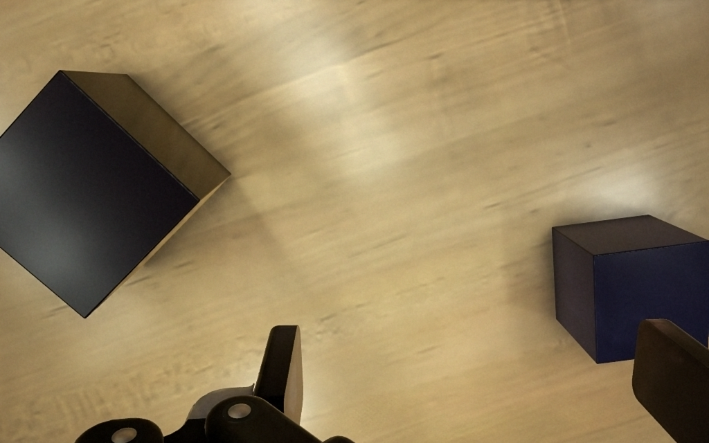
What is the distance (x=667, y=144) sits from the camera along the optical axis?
285 millimetres

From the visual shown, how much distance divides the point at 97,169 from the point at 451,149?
0.157 m

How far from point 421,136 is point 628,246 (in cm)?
10.3

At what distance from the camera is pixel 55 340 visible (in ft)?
0.984

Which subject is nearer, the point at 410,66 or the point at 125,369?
the point at 410,66

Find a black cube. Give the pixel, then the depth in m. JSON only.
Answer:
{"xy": [61, 175], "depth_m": 0.213}

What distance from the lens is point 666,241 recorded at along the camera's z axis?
24.9 centimetres

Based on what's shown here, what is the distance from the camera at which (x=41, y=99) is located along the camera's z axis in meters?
0.207

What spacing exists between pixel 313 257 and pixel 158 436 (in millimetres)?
196

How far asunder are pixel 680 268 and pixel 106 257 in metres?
0.231

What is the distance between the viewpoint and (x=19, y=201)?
21.5 cm

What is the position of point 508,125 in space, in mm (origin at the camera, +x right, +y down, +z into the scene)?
(73, -46, 281)

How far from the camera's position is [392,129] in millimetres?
280

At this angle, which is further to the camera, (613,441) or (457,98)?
(613,441)

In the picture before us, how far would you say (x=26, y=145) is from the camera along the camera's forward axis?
0.211m

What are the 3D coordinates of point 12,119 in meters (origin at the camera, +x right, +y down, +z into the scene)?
(-0.159, -0.048, 0.274)

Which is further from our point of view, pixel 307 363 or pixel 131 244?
pixel 307 363

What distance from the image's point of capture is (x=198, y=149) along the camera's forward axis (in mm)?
269
